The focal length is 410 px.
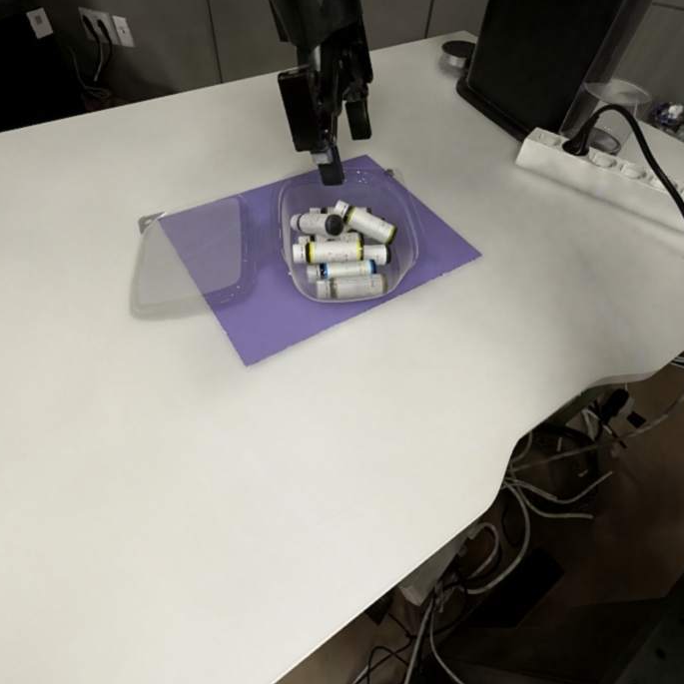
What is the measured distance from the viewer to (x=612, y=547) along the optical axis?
1024 mm

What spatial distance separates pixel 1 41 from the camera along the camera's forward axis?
1.461 m

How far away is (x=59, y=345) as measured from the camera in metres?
0.410

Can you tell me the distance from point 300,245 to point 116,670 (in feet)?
1.270

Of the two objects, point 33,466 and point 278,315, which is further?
point 278,315

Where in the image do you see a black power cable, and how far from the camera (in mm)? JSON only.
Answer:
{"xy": [679, 202], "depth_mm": 488}

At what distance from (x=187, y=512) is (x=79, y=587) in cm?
8.4

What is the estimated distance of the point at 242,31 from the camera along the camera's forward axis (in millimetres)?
1661

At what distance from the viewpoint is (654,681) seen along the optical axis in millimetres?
254

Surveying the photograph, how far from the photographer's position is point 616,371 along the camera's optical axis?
430mm

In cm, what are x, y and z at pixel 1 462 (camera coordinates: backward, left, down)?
(-34.1, 28.6, 10.2)

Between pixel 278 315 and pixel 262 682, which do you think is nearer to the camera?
pixel 262 682

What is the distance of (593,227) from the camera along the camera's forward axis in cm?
57.0

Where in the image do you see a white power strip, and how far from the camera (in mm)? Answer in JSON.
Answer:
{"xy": [632, 186], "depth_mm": 573}

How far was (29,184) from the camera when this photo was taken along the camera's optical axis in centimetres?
55.7

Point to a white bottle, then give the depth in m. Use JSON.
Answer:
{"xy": [373, 228], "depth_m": 0.480}

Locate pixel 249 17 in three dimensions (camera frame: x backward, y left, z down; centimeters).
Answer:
(-161.0, 36.1, -125.9)

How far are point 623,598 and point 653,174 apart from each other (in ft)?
3.129

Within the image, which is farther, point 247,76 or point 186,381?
point 247,76

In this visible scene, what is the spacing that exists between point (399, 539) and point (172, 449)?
207 millimetres
